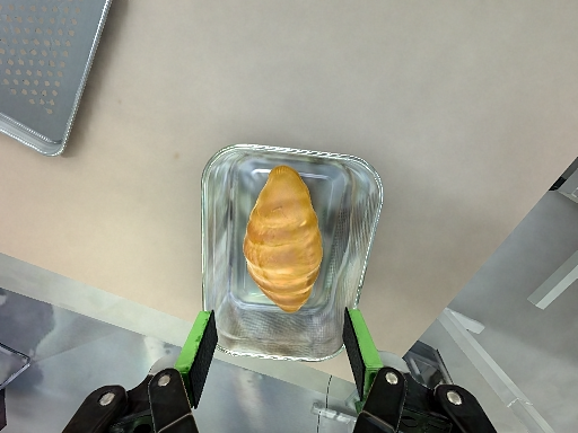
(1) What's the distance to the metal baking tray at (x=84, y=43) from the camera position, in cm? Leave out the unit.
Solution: 19.0
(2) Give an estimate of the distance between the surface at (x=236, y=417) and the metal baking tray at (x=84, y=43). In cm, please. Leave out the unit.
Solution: 206.8
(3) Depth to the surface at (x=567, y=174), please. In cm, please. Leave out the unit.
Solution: 108.0
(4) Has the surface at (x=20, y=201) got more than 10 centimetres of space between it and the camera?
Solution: Yep
